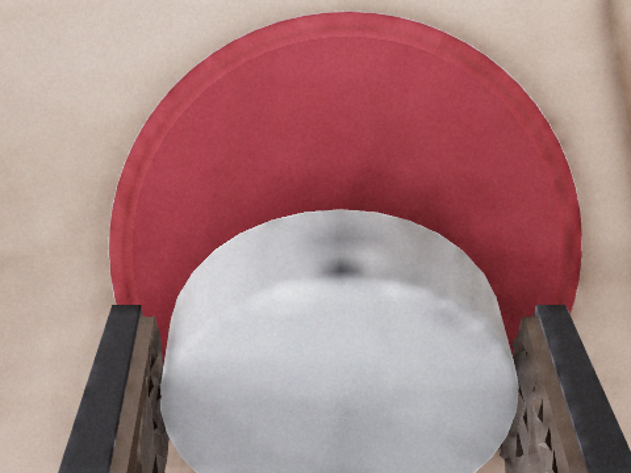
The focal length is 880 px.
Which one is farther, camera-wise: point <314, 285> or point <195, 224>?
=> point <195, 224>
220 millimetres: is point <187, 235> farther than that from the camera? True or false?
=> false
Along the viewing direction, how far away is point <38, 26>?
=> around 160 millimetres
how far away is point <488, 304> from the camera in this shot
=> around 118 millimetres
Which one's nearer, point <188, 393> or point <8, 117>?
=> point <188, 393>
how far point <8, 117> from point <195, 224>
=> around 40 millimetres
